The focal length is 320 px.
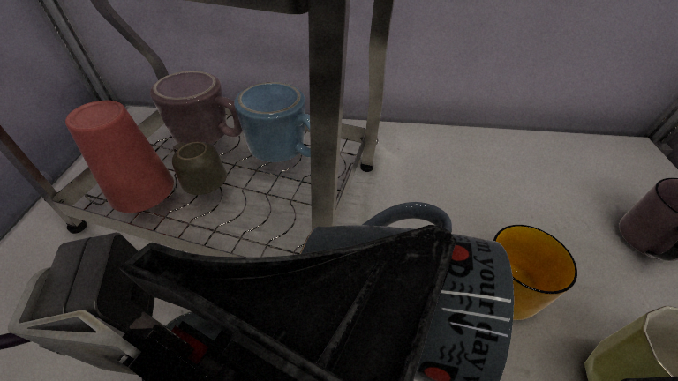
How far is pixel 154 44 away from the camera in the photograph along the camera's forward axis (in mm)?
635

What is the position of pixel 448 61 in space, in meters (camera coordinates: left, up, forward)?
(-0.210, 0.249, 0.619)

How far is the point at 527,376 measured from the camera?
0.360m

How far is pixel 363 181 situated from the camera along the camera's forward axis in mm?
563

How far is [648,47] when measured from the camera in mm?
575

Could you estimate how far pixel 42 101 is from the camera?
0.594 meters

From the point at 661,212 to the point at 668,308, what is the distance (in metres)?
0.196

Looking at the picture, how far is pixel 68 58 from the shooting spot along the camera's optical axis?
2.090 feet

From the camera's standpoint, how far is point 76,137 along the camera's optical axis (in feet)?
1.182

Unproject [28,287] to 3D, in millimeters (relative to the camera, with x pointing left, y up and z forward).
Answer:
(125, -39, 130)

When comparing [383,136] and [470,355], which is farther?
[383,136]

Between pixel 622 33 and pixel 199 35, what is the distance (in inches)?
30.14

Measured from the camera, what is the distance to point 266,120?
0.446 metres

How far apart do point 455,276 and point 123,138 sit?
404 mm

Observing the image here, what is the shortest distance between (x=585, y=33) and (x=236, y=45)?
63.7 cm

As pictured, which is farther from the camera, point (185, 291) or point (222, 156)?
point (222, 156)

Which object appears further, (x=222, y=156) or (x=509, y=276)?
(x=222, y=156)
